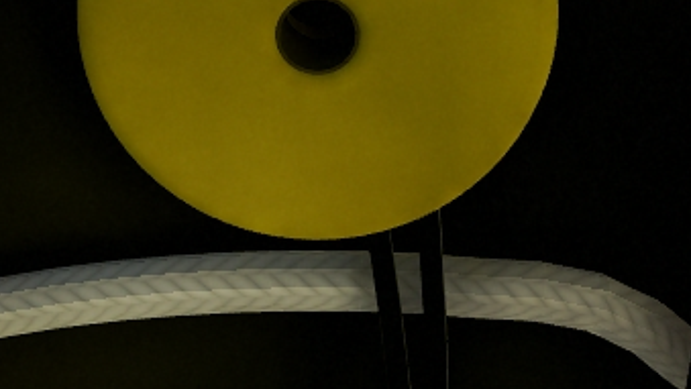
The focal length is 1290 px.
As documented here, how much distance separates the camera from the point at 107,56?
96 mm

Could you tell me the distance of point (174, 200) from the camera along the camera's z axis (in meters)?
0.114

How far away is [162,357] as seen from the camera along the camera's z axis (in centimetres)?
12.2

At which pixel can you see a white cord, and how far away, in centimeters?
[272,269], 11.2 centimeters

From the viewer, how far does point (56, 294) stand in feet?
0.369

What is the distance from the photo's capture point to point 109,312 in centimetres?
11.3

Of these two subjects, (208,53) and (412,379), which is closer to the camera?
(208,53)

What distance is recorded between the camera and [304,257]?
0.371ft

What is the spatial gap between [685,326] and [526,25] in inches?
1.46

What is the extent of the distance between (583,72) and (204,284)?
0.121 ft

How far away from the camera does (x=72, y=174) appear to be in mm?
112

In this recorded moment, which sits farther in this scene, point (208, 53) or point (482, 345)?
point (482, 345)

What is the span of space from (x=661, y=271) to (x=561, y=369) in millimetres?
14

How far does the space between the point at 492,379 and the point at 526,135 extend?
0.087 ft

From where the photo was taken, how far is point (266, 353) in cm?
12.3

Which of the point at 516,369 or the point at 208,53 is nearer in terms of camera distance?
the point at 208,53

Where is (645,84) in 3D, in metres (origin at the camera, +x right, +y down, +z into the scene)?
(0.025, -0.009, 0.110)

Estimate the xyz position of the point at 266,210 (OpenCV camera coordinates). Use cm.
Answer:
(-0.6, 0.1, 10.3)
